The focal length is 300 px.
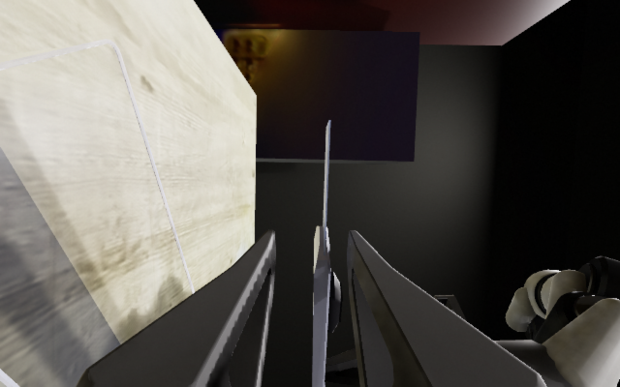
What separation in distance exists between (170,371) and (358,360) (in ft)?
0.227

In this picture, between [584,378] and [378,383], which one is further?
[584,378]

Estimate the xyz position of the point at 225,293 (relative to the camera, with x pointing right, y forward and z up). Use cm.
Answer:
(-2.0, 7.1, -2.3)

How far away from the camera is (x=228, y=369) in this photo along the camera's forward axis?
0.205ft

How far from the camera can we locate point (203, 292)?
0.071 metres

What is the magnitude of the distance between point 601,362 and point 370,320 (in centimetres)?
17.3

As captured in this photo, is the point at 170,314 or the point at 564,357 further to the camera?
the point at 564,357

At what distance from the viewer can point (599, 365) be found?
17.3cm

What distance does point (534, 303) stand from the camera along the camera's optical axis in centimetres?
40.5

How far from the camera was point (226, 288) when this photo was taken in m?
0.073

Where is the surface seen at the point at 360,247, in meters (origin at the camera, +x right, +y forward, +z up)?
(0.017, 0.100, -0.018)

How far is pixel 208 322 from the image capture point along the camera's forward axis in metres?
0.060

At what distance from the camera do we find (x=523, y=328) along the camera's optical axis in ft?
1.543

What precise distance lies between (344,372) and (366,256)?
15.8 cm

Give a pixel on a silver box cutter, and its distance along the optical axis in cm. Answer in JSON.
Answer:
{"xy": [327, 322], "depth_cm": 14.2}

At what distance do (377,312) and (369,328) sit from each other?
0.030m

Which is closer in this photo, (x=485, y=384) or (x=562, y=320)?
(x=485, y=384)

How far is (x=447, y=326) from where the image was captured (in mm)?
60
